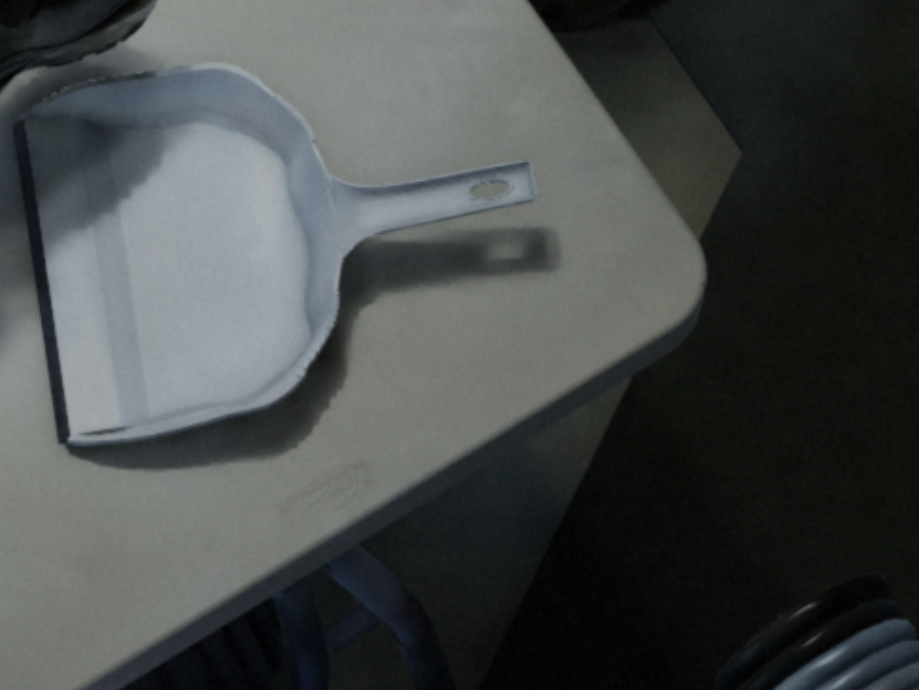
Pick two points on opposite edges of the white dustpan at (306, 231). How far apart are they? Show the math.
Real size ≈ 33.2 cm
Edge pixels: (34, 271), (534, 198)
Size in pixels = √((534 − 34)² + (271 − 198)²) = 505 px
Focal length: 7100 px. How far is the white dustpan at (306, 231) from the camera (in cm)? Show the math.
Distance = focal length × real size ÷ size in pixels = 7100 × 33.2 ÷ 505 = 466.8 cm
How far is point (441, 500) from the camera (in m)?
5.520
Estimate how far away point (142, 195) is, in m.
4.689
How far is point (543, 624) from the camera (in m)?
5.473
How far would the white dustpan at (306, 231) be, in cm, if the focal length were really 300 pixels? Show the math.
Distance = focal length × real size ÷ size in pixels = 300 × 33.2 ÷ 505 = 19.7 cm
